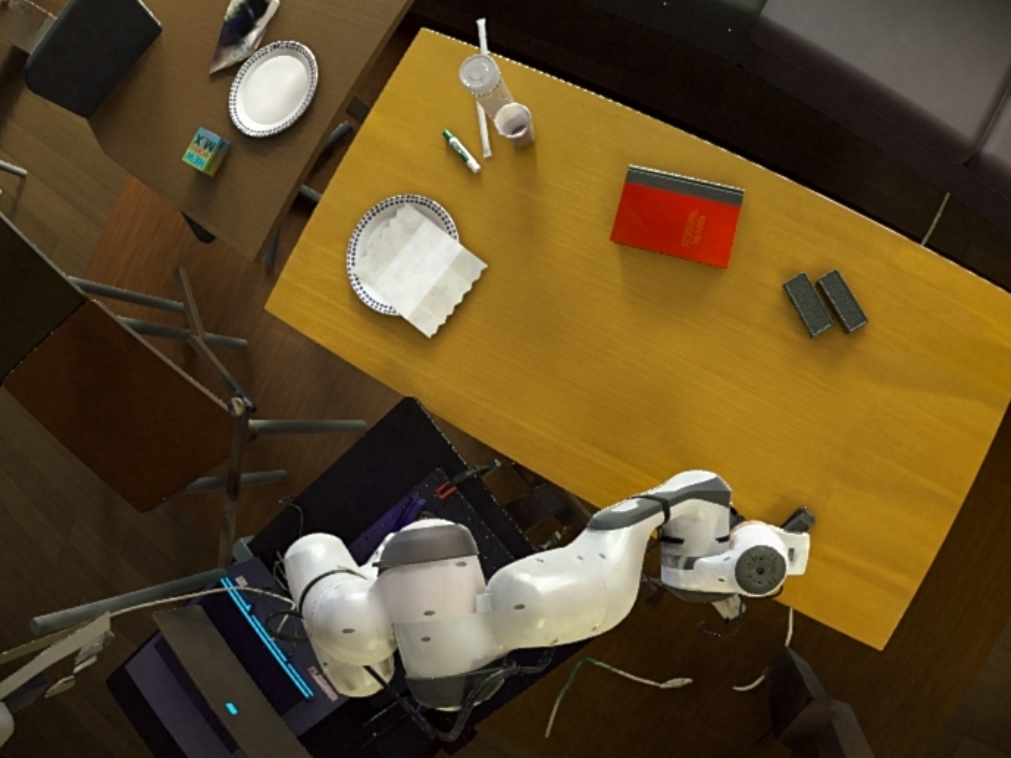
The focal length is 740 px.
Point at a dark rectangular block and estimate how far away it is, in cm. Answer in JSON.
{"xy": [814, 326], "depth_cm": 136.8}
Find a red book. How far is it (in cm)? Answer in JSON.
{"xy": [692, 212], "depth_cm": 142.1}
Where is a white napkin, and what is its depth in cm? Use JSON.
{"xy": [416, 262], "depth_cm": 155.7}
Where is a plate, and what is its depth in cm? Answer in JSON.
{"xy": [272, 77], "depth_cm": 171.3}
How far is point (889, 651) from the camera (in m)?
1.94
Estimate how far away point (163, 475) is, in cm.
161.3
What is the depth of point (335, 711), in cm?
137.4
